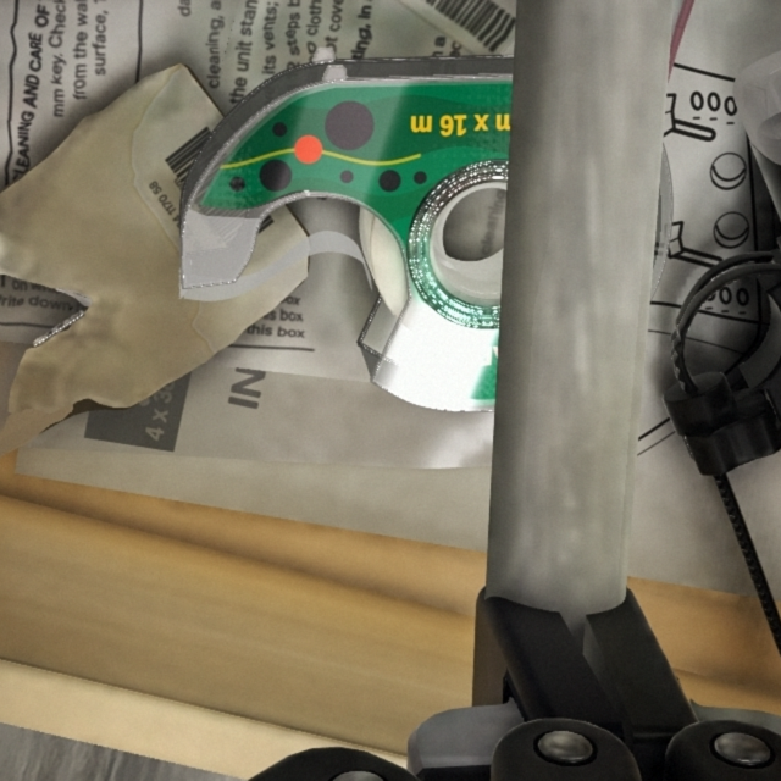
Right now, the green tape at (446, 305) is 13.4 cm from the gripper tips.
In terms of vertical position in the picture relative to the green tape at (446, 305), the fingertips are further down.
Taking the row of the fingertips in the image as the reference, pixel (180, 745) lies below it.
